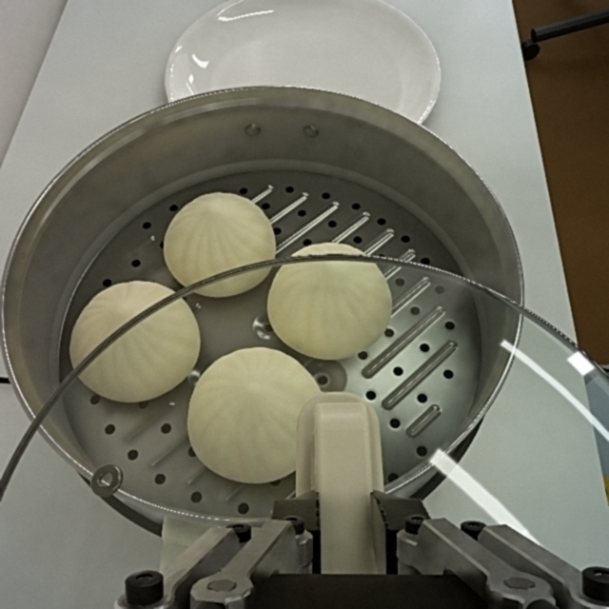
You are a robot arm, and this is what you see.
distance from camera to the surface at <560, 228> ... 158.9 cm
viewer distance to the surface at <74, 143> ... 73.4 cm
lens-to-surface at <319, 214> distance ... 49.5 cm
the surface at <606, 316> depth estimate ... 146.0 cm
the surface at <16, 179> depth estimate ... 70.7 cm
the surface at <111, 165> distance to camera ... 44.9 cm
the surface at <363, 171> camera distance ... 50.0 cm
